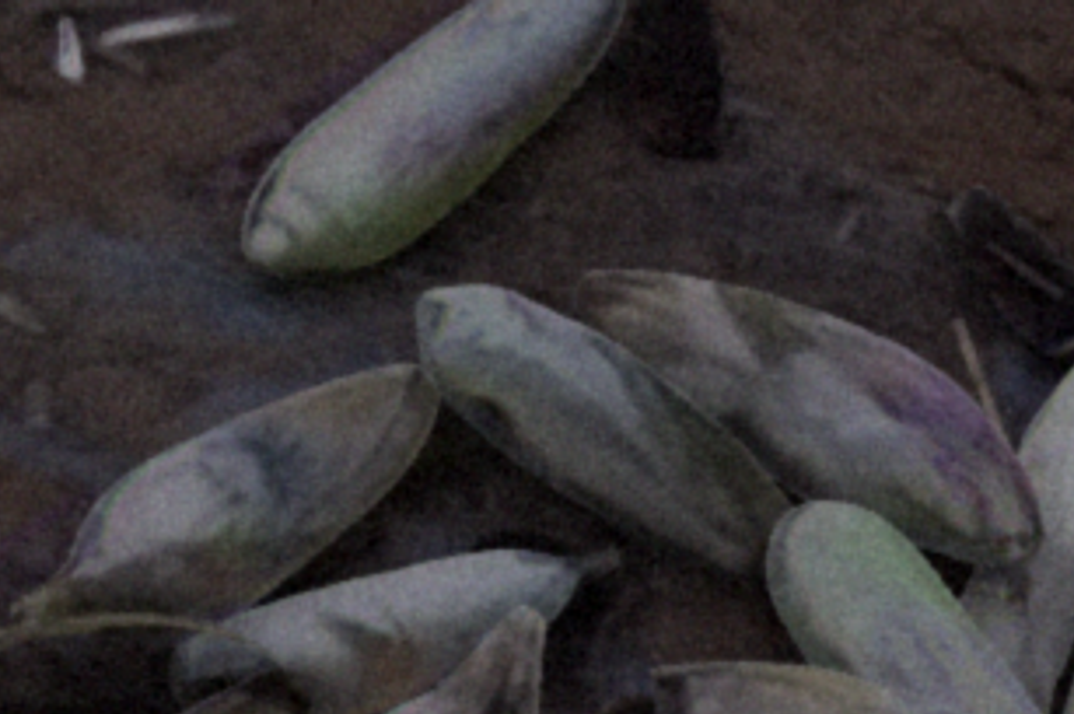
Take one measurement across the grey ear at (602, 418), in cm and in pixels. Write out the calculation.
Real size: about 5.7 cm
Edge pixels: (556, 489), (642, 360)
Size in the image = sqrt((642 - 556)^2 + (489 - 360)^2) = 155 px
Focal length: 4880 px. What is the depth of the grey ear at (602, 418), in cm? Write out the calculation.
Distance from the camera = focal length * real size / size in the image = 4880 * 5.7 / 155 = 179.5 cm
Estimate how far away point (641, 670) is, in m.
1.751
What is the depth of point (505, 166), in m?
1.960
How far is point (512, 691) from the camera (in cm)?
165.4
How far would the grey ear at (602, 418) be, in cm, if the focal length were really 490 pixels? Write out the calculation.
Distance from the camera = focal length * real size / size in the image = 490 * 5.7 / 155 = 18.0 cm
